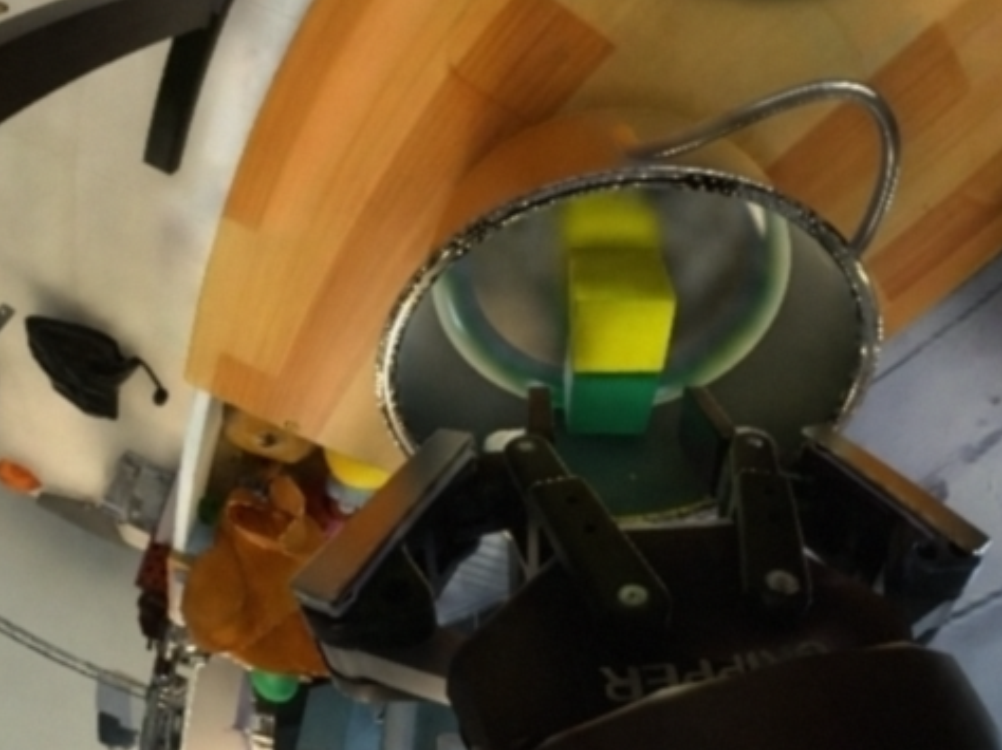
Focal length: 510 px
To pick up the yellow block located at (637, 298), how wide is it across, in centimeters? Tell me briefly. I'd say 3.1 centimetres.
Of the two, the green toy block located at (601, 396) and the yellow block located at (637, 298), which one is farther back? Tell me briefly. I'd go with the green toy block.
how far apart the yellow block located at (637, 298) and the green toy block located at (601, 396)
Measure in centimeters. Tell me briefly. The distance is about 4.1 centimetres.
